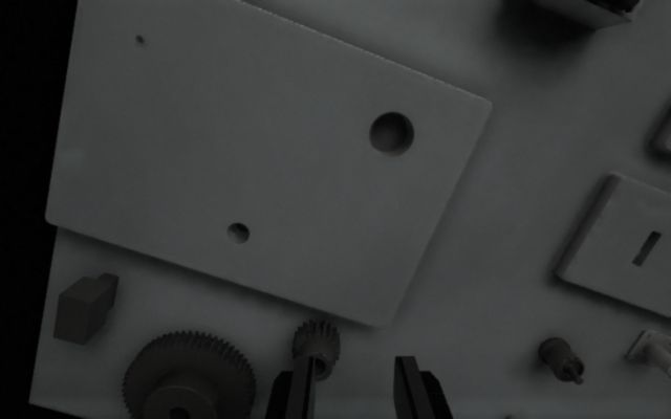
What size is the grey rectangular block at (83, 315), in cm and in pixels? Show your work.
Real span ≈ 2.7 cm
Edges: (78, 344), (90, 277)
Span in pixels = √((90 − 78)² + (344 − 277)²) = 68 px
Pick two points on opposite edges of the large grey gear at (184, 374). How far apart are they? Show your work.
Real span ≈ 6.0 cm
Edges: (125, 374), (254, 374)
Span in pixels = 254 − 125 = 129 px
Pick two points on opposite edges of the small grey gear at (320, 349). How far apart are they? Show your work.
Real span ≈ 2.5 cm
Edges: (297, 326), (335, 364)
Span in pixels = √((335 − 297)² + (364 − 326)²) = 54 px
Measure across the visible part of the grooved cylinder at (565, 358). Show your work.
Real span ≈ 1.4 cm
Edges: (552, 371), (574, 352)
Span in pixels = √((574 − 552)² + (371 − 352)²) = 29 px
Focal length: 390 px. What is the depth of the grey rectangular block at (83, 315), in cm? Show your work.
Distance from the camera = focal length × real span ÷ span in pixels = 390 × 2.7 ÷ 68 = 15.5 cm
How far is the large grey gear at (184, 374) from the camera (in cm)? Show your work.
Distance from the camera = focal length × real span ÷ span in pixels = 390 × 6.0 ÷ 129 = 18.1 cm
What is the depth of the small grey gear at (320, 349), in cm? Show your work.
Distance from the camera = focal length × real span ÷ span in pixels = 390 × 2.5 ÷ 54 = 18.1 cm
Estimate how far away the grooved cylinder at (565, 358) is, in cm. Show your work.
Distance from the camera = focal length × real span ÷ span in pixels = 390 × 1.4 ÷ 29 = 18.8 cm
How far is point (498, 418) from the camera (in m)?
0.203
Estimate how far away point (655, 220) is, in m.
0.162
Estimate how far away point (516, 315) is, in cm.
18.5
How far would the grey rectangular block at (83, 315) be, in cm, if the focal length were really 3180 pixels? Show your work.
Distance from the camera = focal length × real span ÷ span in pixels = 3180 × 2.7 ÷ 68 = 126.3 cm
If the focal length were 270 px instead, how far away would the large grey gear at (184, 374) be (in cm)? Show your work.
Distance from the camera = focal length × real span ÷ span in pixels = 270 × 6.0 ÷ 129 = 12.6 cm
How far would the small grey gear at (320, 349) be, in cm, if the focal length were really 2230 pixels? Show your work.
Distance from the camera = focal length × real span ÷ span in pixels = 2230 × 2.5 ÷ 54 = 103.2 cm
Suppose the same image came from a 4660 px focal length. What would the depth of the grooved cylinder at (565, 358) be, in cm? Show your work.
Distance from the camera = focal length × real span ÷ span in pixels = 4660 × 1.4 ÷ 29 = 225.0 cm
